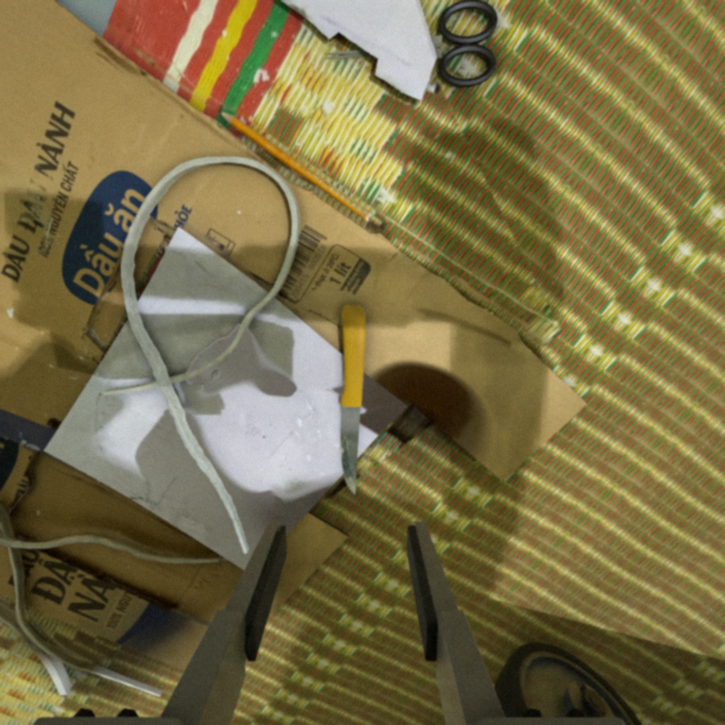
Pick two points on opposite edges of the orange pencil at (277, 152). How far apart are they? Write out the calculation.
True span: about 15.8 cm
Edges: (217, 110), (380, 224)
Span in the image = sqrt((380 - 217)^2 + (224 - 110)^2) = 199 px
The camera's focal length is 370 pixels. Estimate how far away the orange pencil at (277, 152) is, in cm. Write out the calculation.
Distance from the camera = focal length * true span / span in the image = 370 * 15.8 / 199 = 29.4 cm
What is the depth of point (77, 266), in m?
0.327
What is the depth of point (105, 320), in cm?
34.5
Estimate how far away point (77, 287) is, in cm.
33.2
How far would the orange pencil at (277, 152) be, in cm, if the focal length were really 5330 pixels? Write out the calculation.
Distance from the camera = focal length * true span / span in the image = 5330 * 15.8 / 199 = 423.2 cm
